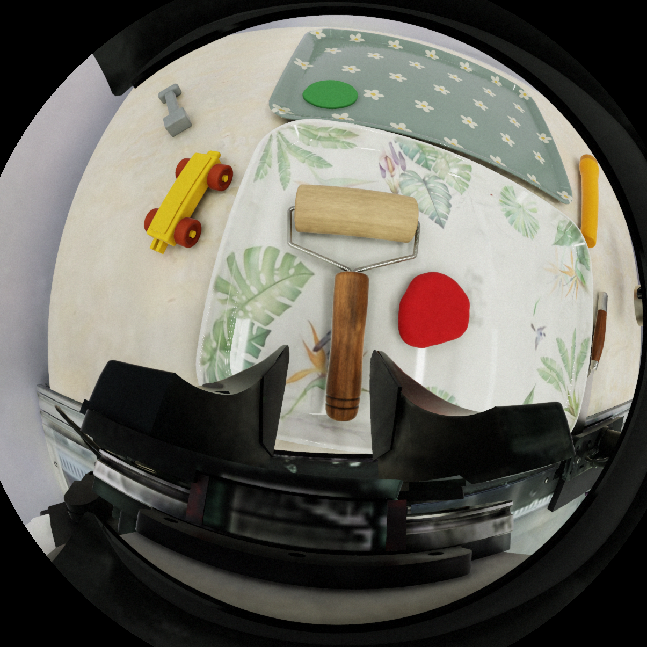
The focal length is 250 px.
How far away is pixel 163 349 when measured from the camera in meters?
0.212

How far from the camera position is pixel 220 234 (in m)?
0.218

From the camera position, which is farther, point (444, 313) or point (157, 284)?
point (157, 284)

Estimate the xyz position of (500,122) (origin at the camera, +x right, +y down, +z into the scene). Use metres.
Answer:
(0.266, -0.311, 0.226)

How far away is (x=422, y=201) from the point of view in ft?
0.710

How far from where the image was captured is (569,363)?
0.210m

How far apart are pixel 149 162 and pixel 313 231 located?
25.6 centimetres

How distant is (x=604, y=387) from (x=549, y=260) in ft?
0.860

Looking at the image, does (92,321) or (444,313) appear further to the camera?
(92,321)

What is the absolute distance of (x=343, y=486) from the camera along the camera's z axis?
27 millimetres

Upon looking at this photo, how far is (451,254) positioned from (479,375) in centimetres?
12.1

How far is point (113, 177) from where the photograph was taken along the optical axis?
0.221 meters

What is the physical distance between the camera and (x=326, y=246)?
21.3cm

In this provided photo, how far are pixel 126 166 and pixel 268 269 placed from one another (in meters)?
0.283

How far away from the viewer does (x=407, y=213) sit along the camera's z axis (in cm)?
17.4

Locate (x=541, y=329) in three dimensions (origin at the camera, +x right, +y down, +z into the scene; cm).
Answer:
(25.1, 0.5, 21.2)
